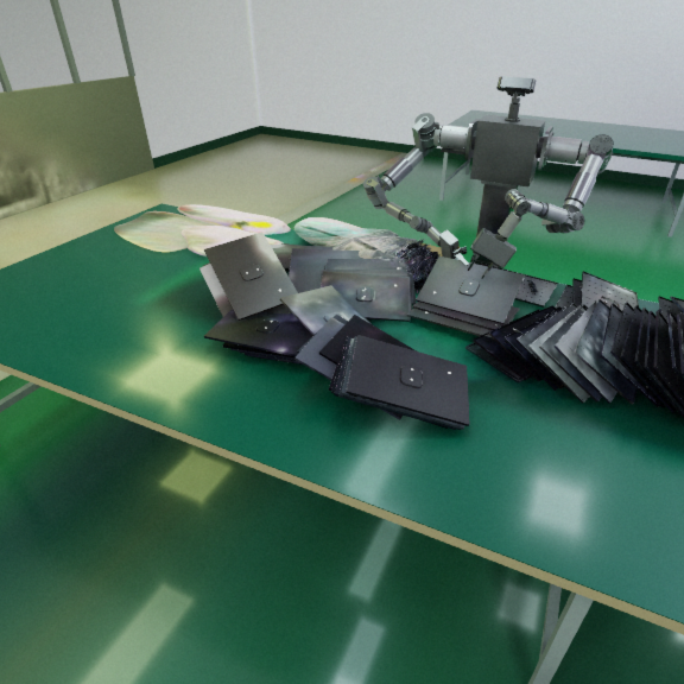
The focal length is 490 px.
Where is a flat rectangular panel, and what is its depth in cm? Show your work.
Pixel: (486, 296)
Edges: (428, 276), (513, 299)
Span in the image = √((513 − 428)² + (299 − 276)²) = 88 px
True span ≈ 37.1 cm
Depth = focal length × true span ÷ span in the image = 490 × 37.1 ÷ 88 = 206.6 cm
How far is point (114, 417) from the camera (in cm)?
254.8
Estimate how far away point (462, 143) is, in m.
2.276
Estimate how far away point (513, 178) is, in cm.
223.7
